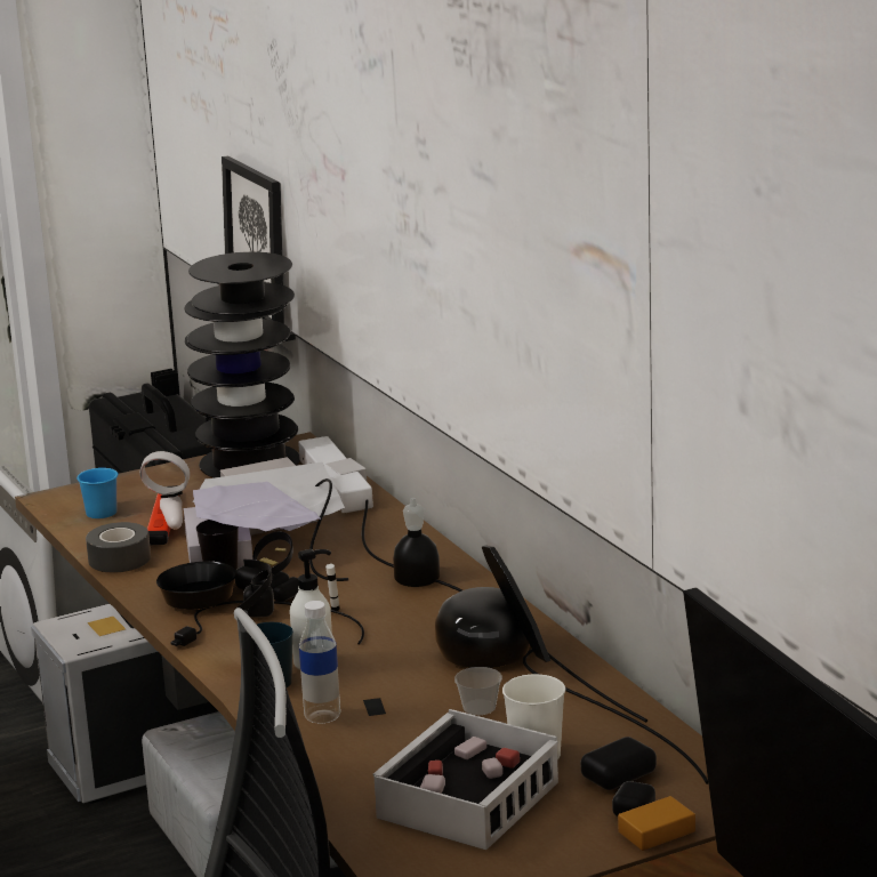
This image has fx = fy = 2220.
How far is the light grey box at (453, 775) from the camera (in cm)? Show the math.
Real size ≈ 21.8 cm
Edge pixels: (391, 759), (541, 798)
Size in pixels = √((541 − 391)² + (798 − 759)²) = 155 px
Depth = focal length × real size / size in pixels = 2220 × 21.8 / 155 = 312.2 cm
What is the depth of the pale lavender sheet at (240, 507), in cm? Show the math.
Real size ≈ 18.3 cm
Edge pixels: (196, 511), (299, 503)
Size in pixels = √((299 − 196)² + (511 − 503)²) = 103 px
Depth = focal length × real size / size in pixels = 2220 × 18.3 / 103 = 394.4 cm
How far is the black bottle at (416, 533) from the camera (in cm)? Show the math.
Real size ≈ 14.8 cm
Edge pixels: (416, 501), (416, 586)
Size in pixels = 586 − 501 = 85 px
Depth = focal length × real size / size in pixels = 2220 × 14.8 / 85 = 386.5 cm
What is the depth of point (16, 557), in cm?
496.2
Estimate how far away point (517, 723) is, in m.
3.219
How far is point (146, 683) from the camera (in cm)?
453.9
